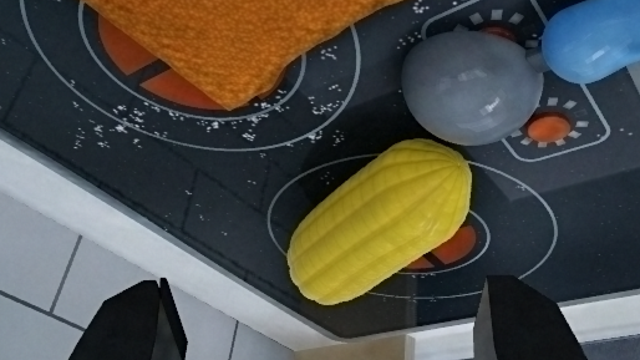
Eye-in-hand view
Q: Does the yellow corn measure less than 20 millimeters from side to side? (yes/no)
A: No
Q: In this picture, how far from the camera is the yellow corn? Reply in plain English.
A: It's about 201 millimeters away.
